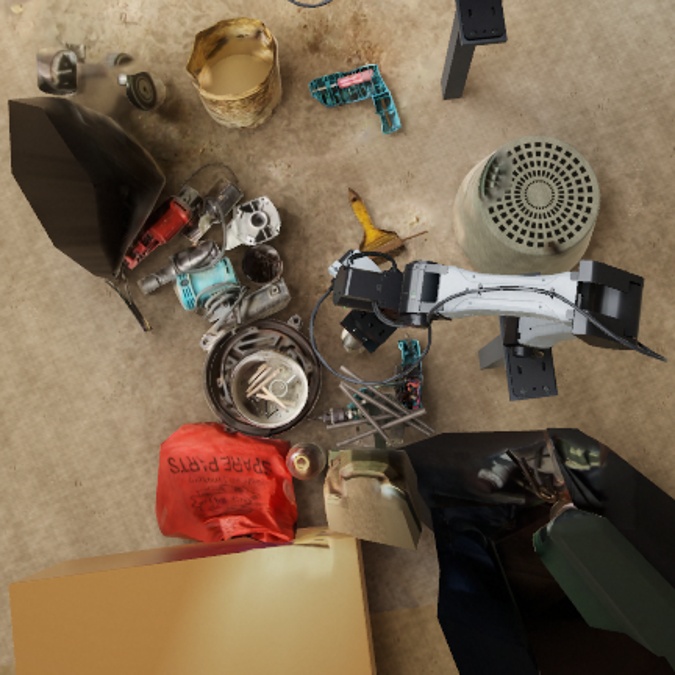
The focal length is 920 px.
**Question:** How wide does the red bag near (214, 469) measure? (Unit: m) Reply in plain English.
**Answer:** The breadth of the red bag near (214, 469) is about 0.3 m.

**Question:** Compute the depth of the yellow brush near (380, 239) in camera coordinates. (Unit: m) Reply in plain English.
**Answer:** The depth of the yellow brush near (380, 239) is 2.0 m.

